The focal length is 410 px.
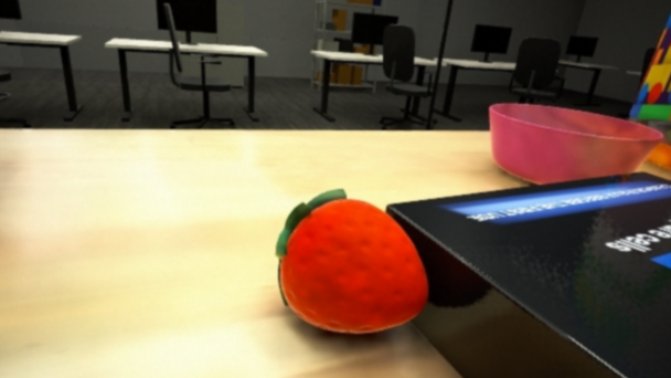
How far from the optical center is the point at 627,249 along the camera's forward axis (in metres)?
0.141

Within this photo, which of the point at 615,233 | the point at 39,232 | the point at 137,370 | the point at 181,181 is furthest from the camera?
the point at 181,181

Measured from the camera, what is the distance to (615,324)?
10.3cm

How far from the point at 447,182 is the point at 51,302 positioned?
24.3 centimetres

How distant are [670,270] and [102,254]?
0.205 metres

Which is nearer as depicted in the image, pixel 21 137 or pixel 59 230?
pixel 59 230

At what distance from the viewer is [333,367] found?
12.7 centimetres

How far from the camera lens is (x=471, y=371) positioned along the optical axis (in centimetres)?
12.4

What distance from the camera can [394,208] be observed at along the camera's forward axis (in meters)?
0.154

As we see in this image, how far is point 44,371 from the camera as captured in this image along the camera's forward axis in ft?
0.375

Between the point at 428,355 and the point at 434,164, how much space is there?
0.222 metres

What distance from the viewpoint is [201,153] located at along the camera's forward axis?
30.5 cm

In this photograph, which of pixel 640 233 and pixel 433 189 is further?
pixel 433 189

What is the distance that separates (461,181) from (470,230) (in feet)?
0.557

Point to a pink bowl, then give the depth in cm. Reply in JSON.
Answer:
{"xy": [547, 156], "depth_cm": 29.4}

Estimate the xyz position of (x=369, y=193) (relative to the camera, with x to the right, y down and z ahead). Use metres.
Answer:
(0.022, 0.003, 0.264)

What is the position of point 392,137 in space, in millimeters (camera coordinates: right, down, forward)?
(56, -51, 409)

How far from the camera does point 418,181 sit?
296 millimetres
